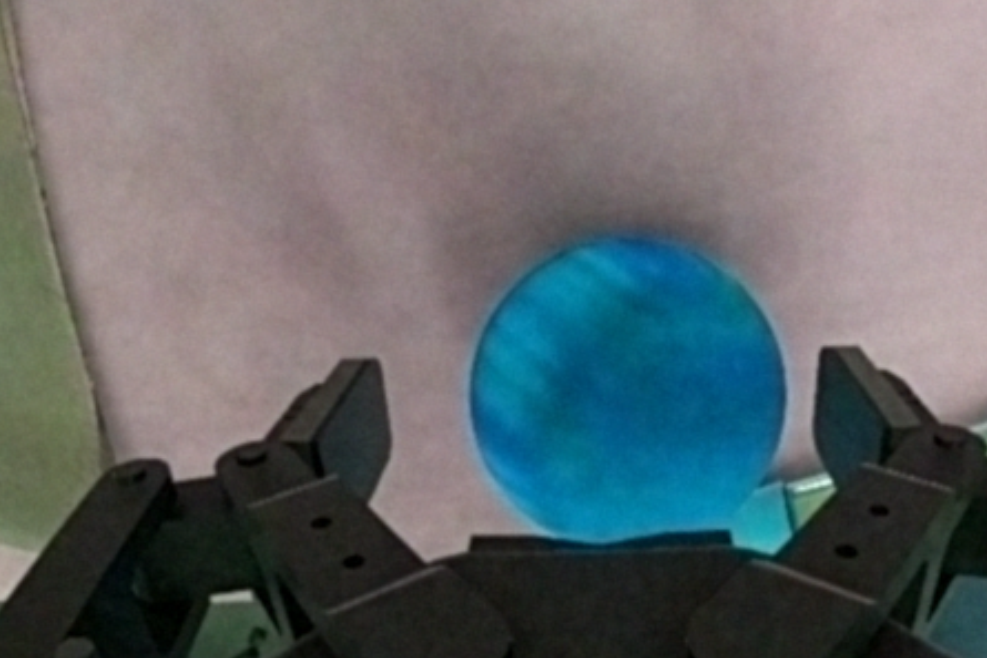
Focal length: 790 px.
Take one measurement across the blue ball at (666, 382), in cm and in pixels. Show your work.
Real span ≈ 5.8 cm
Edges: (470, 408), (784, 367)
Apparent span = √((784 − 470)² + (408 − 367)²) = 317 px
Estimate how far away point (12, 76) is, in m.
0.133
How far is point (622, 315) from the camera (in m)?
0.131
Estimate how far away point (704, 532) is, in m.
0.090
